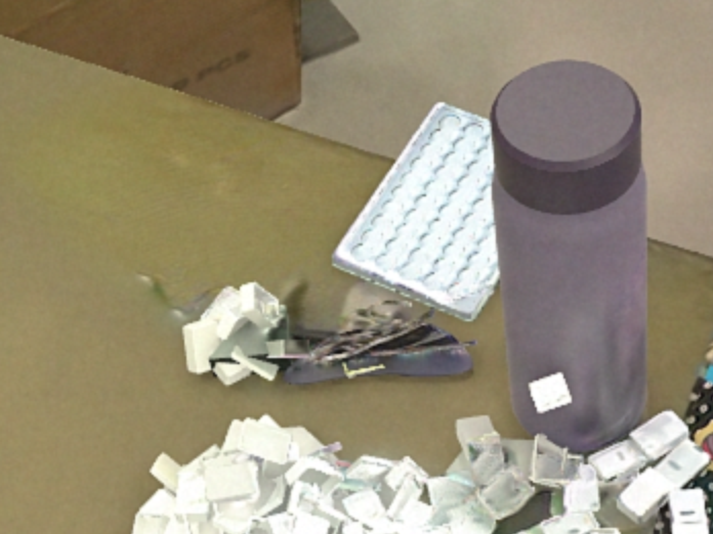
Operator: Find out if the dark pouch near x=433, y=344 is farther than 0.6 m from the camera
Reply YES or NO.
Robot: YES
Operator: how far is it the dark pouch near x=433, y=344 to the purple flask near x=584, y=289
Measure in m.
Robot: 0.18 m
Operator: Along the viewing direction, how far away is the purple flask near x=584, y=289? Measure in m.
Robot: 1.07 m
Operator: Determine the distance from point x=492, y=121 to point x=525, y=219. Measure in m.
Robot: 0.05 m
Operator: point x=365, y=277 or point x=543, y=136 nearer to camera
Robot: Point x=543, y=136
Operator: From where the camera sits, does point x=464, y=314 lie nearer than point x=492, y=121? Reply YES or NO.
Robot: NO
